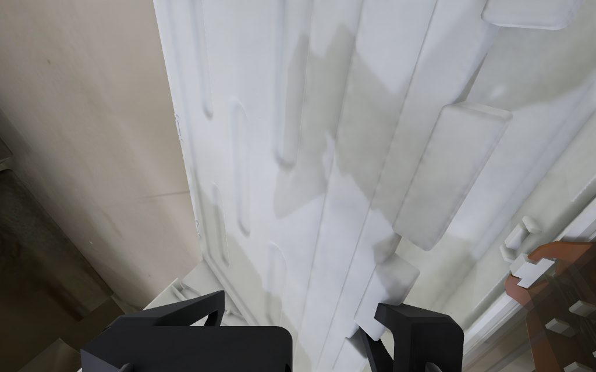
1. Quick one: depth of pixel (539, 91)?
I'd estimate 16.2 cm.
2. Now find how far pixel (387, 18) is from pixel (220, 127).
Just about 16.1 cm.
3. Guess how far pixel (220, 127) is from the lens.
Pixel (220, 127) sits about 20.9 cm away.
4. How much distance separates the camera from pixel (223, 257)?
It's 34.4 cm away.
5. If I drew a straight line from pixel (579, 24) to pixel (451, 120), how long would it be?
About 15.6 cm.
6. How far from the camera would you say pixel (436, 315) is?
9.7 cm.
